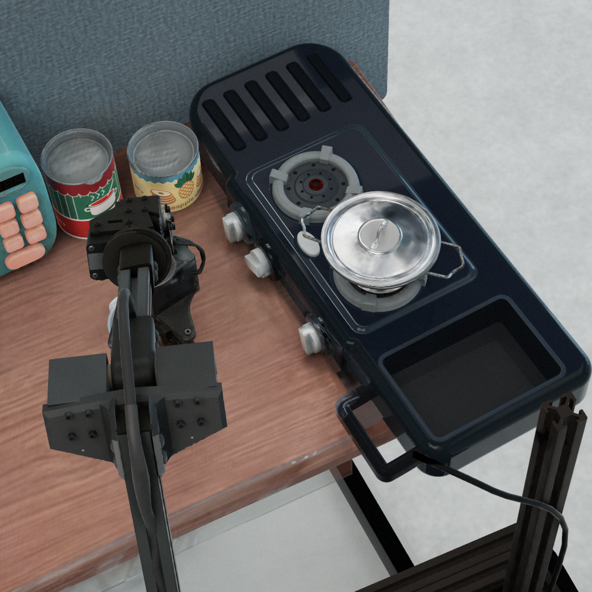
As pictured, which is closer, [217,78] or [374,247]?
[374,247]

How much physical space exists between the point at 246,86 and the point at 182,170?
0.413ft

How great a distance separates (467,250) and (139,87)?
0.359 meters

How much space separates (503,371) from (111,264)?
0.387 meters

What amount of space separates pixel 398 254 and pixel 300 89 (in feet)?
0.836

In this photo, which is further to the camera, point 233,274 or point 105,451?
point 233,274

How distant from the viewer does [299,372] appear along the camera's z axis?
4.252 feet

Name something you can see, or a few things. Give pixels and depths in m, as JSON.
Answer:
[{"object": "yellow container", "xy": [163, 144], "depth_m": 1.384}, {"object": "stove knob", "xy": [237, 234], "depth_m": 1.355}, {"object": "food can", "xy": [80, 194], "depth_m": 1.327}, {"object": "silver lid", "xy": [402, 233], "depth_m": 1.257}]

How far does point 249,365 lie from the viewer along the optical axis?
1.302m

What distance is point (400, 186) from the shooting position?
1.352 meters

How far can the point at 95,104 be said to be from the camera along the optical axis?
4.632ft

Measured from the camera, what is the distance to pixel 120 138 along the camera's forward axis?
1.466m

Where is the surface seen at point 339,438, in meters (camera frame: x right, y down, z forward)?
(0.037, 0.121, 1.258)

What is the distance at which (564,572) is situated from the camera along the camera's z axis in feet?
4.125

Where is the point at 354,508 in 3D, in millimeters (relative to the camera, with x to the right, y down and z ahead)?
(78, 287, 2002)

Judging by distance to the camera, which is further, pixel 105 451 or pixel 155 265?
pixel 155 265

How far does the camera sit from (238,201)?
1.359 m

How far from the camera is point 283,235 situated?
1.327m
